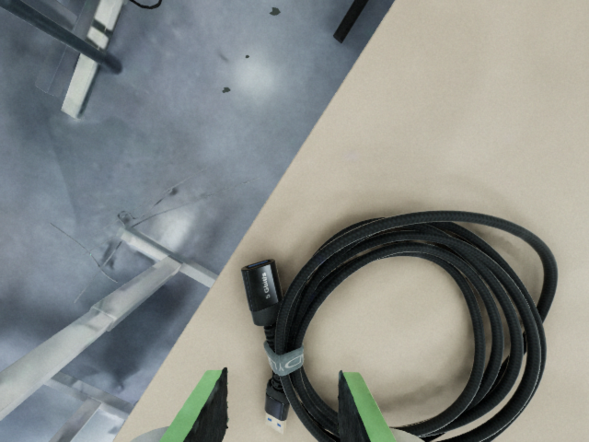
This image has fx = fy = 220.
Question: Between the black coiled usb cable at pixel 281,393 and pixel 25,302, what's closest to the camera?
Answer: the black coiled usb cable at pixel 281,393

Question: Checking: how far is pixel 398,325 from my camera right now? A rough figure will do.
Answer: around 12 centimeters

Question: Find the distance between pixel 375,343 and the camera. A rough figure will do.
Answer: around 12 centimeters

Question: Is the camera more than 4 centimeters away from pixel 415,70? Write 1 for yes and 0 for no.
Answer: 1

Question: depth from camera for pixel 243,105
A rough figure will do.
Answer: around 90 centimeters

Question: Looking at this photo, what's the depth of pixel 522,216? A rough figure will do.
Answer: around 11 centimeters

